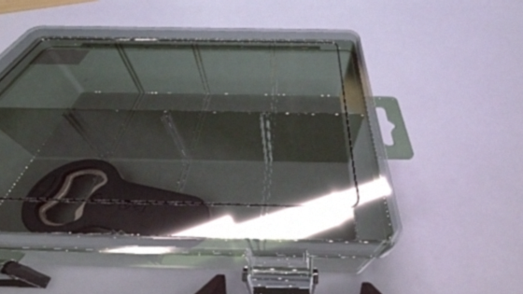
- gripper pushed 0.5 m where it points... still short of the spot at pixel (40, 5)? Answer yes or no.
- no
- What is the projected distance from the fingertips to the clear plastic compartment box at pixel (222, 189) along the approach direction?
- around 0.011 m
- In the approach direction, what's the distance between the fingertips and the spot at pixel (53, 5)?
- around 0.294 m
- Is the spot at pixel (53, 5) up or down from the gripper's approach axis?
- up
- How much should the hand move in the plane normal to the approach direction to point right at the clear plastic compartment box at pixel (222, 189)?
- left 0.025 m, then up 0.036 m
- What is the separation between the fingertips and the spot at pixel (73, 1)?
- around 0.434 m
